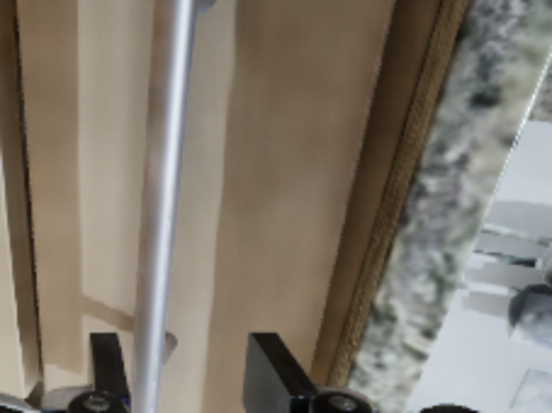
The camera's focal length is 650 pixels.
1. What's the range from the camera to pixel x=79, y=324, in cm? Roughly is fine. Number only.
25
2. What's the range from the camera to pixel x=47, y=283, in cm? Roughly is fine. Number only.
25
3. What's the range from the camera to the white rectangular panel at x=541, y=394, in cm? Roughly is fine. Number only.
97
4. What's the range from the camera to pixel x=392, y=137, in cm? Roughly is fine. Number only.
23
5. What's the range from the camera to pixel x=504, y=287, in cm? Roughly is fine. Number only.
89
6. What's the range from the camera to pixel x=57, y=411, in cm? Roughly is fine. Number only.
12
